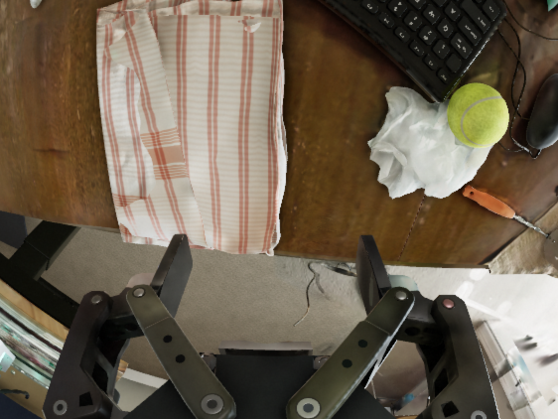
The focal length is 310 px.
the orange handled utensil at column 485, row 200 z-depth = 32.5cm.
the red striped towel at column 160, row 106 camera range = 27.9cm.
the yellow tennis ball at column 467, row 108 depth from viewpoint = 23.4cm.
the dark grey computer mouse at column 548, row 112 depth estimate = 24.9cm.
